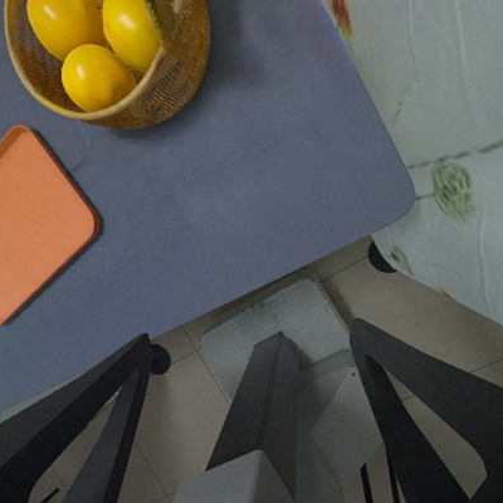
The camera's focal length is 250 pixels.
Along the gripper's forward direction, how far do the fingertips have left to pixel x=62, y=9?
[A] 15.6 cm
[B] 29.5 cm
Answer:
B
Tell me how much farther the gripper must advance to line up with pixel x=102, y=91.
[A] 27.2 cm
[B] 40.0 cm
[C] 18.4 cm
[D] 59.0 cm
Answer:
A
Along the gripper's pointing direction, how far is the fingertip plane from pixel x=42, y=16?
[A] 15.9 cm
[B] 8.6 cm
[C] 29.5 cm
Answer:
C
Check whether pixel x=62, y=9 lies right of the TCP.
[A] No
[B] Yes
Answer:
A
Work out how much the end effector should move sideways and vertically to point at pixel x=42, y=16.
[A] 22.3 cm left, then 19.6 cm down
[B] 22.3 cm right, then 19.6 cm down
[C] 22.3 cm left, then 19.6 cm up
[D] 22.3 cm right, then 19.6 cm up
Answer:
C
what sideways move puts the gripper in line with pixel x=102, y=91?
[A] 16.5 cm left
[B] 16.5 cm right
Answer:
A
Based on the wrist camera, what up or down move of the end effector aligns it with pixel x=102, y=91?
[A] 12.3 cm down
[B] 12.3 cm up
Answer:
B
